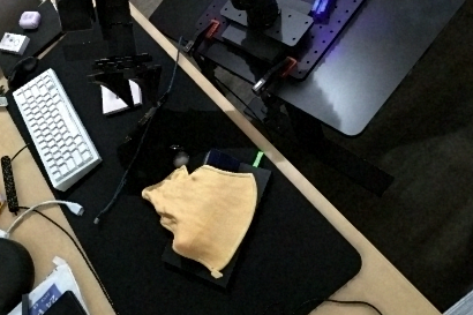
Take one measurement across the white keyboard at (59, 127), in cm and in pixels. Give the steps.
Real size ≈ 11.8 cm
Edges: (34, 141), (79, 117)
Apparent size = √((79 - 34)² + (141 - 117)²) = 51 px
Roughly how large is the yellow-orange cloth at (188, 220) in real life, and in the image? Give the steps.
Real size ≈ 15.8 cm
Edges: (173, 249), (218, 169)
Apparent size = √((218 - 173)² + (249 - 169)²) = 92 px
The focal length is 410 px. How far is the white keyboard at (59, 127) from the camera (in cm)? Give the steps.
Depth = focal length · real size / apparent size = 410 · 11.8 / 51 = 94.9 cm
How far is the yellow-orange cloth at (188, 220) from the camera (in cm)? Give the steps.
Depth = focal length · real size / apparent size = 410 · 15.8 / 92 = 70.4 cm
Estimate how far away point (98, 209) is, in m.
0.868
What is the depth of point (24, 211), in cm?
95.0
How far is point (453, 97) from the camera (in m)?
1.388
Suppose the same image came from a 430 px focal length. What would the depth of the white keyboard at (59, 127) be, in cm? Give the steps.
Depth = focal length · real size / apparent size = 430 · 11.8 / 51 = 99.5 cm
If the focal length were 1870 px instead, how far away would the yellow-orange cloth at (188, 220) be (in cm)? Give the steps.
Depth = focal length · real size / apparent size = 1870 · 15.8 / 92 = 321.2 cm
